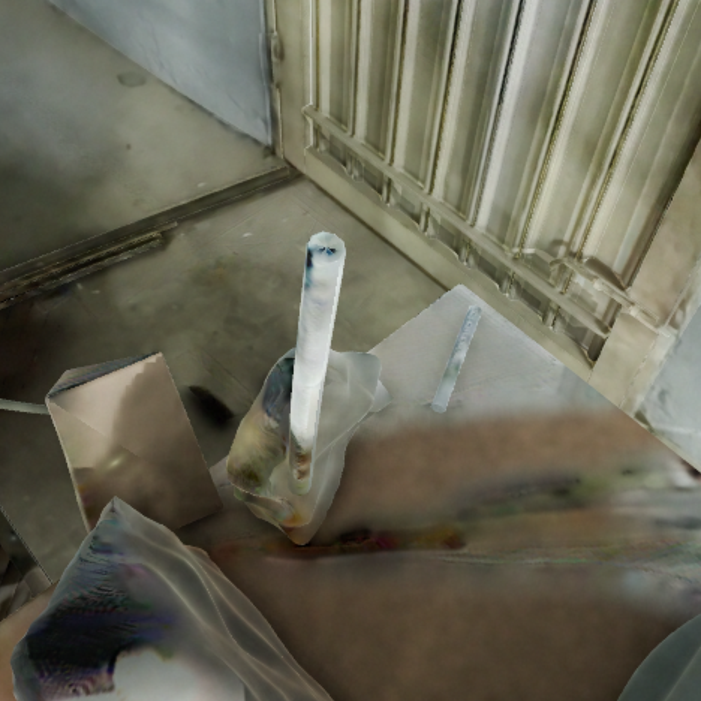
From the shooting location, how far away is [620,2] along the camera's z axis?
1210 millimetres

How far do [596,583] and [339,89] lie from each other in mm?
1574

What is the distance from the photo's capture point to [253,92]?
2.03m

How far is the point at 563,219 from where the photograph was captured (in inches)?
60.26

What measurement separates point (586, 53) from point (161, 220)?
103.6 centimetres

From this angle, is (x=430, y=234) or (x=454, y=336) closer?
(x=454, y=336)

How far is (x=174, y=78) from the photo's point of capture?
2213 mm

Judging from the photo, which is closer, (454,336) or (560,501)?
(560,501)

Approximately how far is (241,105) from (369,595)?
1.87 m

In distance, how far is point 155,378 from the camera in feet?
1.03

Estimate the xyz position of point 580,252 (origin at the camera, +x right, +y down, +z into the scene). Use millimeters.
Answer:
(415, -177, 1541)

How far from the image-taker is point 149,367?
30.8 centimetres

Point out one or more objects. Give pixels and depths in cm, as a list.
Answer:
- beige brown packaging (120, 400): 30.4 cm
- thin grey cord (33, 408): 81.4 cm

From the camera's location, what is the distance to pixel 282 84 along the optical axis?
6.259 ft

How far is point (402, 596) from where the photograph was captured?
380 mm

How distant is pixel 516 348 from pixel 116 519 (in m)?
0.25

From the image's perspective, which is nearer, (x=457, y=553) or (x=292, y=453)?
(x=292, y=453)

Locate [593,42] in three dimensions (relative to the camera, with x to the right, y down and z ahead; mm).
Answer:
(360, -454, 1270)
